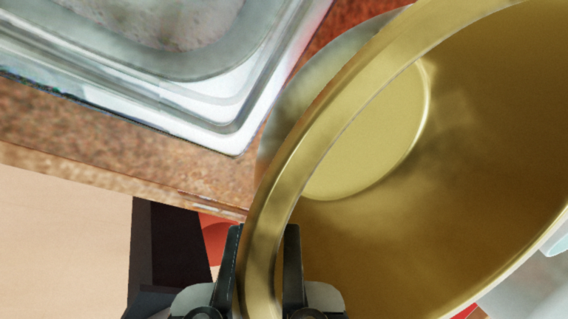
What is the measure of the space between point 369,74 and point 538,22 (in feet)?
0.350

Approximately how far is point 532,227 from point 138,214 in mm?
742

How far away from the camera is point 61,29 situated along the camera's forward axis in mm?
285

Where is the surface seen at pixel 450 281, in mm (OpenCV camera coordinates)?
(105, 77, 196)

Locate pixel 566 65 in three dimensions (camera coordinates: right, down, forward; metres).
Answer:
(0.128, -0.043, 0.142)

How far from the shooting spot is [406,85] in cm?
19.5

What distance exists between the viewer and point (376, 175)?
0.755ft

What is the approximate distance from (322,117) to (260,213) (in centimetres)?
3.1

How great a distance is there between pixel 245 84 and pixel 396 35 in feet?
0.962

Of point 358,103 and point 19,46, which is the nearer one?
point 358,103

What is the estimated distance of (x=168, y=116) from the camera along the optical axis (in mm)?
323

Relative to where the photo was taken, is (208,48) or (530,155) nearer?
(530,155)

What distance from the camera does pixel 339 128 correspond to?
8.0 centimetres

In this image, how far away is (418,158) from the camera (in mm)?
226

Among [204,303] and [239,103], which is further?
[239,103]

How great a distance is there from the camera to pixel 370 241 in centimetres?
22.0

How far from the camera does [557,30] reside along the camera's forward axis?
128mm
